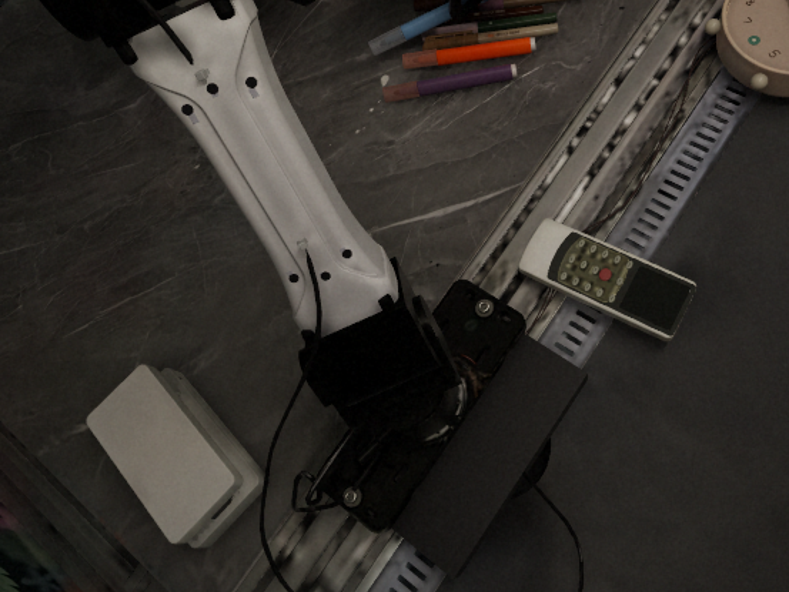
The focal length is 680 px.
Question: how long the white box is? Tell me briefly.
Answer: close to 149 mm

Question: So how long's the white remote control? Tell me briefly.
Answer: That's around 137 mm.

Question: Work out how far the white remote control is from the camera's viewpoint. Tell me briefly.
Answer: 547 mm.

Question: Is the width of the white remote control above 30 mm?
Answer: Yes

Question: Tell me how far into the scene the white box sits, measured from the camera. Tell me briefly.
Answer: 548 mm.

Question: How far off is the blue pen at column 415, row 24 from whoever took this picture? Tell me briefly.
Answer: I'd say 665 mm.

